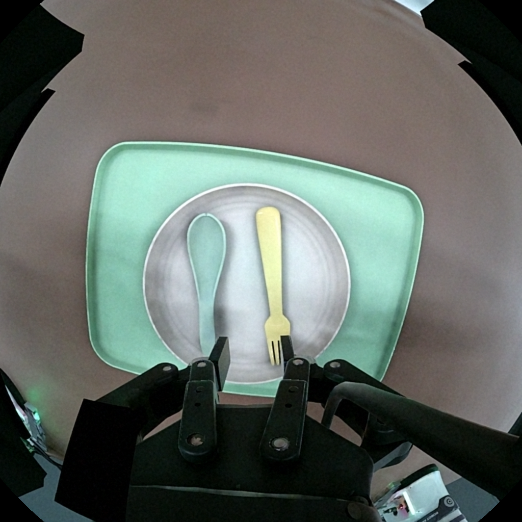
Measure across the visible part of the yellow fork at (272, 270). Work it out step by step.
Actual size ≈ 13.5 cm
Opposite edges: (267, 206), (278, 340)
Size in pixels = sqrt((278 - 267)^2 + (340 - 206)^2) = 134 px
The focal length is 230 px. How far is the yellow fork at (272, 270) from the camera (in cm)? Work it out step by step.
Distance = focal length * actual size / size in pixels = 230 * 13.5 / 134 = 23.2 cm
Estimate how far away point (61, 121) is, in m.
0.199
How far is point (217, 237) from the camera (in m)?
0.215
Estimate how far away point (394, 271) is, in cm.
24.2
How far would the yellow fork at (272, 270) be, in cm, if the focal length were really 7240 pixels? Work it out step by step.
Distance = focal length * actual size / size in pixels = 7240 * 13.5 / 134 = 729.4 cm
